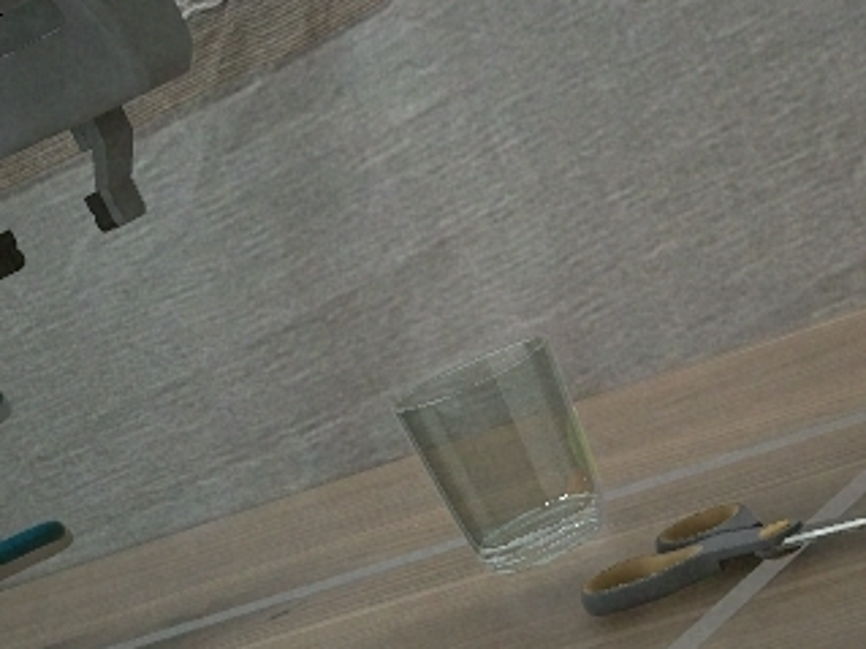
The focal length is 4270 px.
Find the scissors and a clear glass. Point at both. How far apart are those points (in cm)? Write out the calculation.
Scissors: at (680, 566), depth ≈ 173.4 cm
Clear glass: at (506, 397), depth ≈ 190.1 cm
Offset across the image ≈ 10.2 cm
Depth offset = 190.1 - 173.4 = 16.7 cm
Distance = √(offset across the image² + depth offset²) = √(10.2² + 16.7²) = 19.6 cm
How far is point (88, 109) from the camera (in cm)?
176.8
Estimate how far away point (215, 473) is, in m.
2.472
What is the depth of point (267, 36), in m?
2.340
